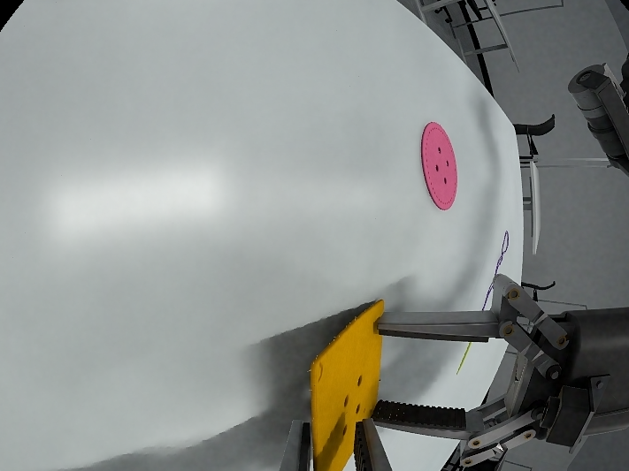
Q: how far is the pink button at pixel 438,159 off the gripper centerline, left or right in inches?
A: Laterally, the pink button at pixel 438,159 lies away from the gripper tips by 3.8 in right.
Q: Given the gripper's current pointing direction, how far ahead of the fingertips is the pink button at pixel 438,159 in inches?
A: Depth-wise, along the approach, the pink button at pixel 438,159 lies in front of the fingers by 4.9 in.
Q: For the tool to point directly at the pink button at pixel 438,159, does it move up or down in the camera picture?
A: To point right at the pink button at pixel 438,159, the image-frame shift for the gripper is up.
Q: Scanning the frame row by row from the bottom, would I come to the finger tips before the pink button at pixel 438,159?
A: Yes.
